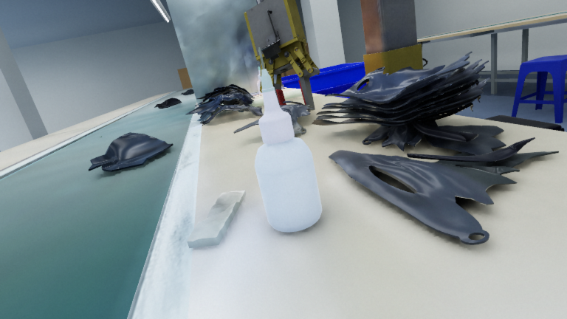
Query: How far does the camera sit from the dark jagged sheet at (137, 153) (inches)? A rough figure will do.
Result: 22 inches
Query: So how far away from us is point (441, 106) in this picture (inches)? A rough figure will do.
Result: 12 inches
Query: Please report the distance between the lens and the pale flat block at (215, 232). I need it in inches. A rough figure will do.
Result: 8 inches
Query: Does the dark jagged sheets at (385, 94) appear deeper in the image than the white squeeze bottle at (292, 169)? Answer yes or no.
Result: Yes
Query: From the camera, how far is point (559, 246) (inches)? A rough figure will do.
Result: 6 inches
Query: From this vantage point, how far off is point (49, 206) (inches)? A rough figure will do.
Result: 15 inches
